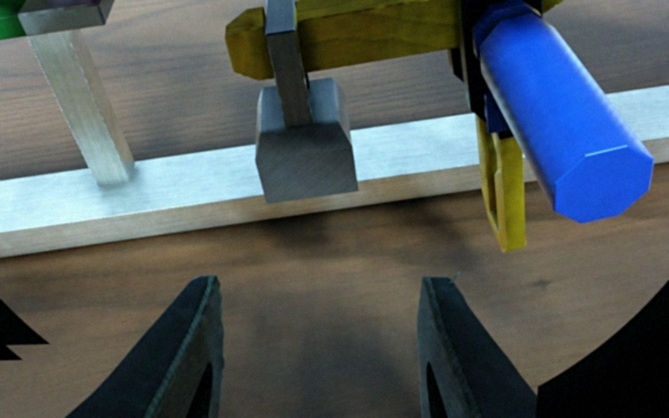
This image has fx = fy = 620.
i need the depth for the surface at (247,188) Answer: ~0.255 m.
Distance between the weight located at (318,142) and the pin located at (554,89) please Answer: ~0.056 m.
please estimate depth for the pin located at (554,89) Answer: ~0.096 m.
Check: the surface at (357,103) nearer than 0.2 m to camera? Answer: No.
Need to know the nearer one: the surface at (275,255) or the weight located at (318,142). Answer: The weight located at (318,142).
Give me the depth of the surface at (470,348). Answer: ~0.089 m.
Is the surface at (363,110) set back farther from the camera than the surface at (151,328)? Answer: Yes.
